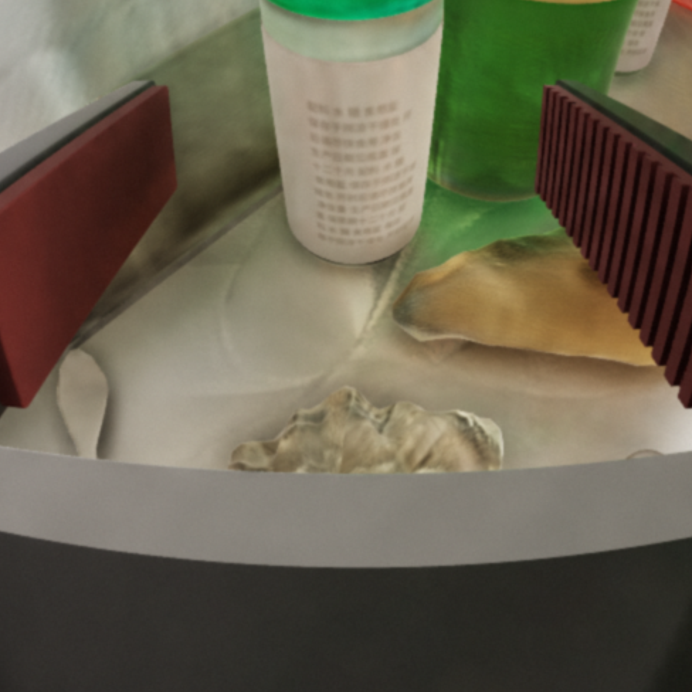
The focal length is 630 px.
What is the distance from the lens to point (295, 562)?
23 mm

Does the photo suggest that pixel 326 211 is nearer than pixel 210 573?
No

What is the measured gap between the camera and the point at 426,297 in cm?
23.7

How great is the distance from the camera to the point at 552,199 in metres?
0.109

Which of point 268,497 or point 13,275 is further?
point 13,275

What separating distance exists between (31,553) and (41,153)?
0.200 feet

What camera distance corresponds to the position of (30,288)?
0.206ft

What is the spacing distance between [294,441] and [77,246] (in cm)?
13.2

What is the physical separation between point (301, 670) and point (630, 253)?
7.2 centimetres

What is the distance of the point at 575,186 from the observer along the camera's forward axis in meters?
0.095

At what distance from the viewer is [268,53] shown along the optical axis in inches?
7.19

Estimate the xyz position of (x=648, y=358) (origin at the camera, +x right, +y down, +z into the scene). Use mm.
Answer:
(114, 8, 221)

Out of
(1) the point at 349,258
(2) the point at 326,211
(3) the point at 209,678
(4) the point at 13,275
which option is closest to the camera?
(3) the point at 209,678

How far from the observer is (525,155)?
24.3 centimetres

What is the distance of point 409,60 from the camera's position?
0.566 feet

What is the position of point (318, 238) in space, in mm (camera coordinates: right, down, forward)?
(-11, -43, 253)
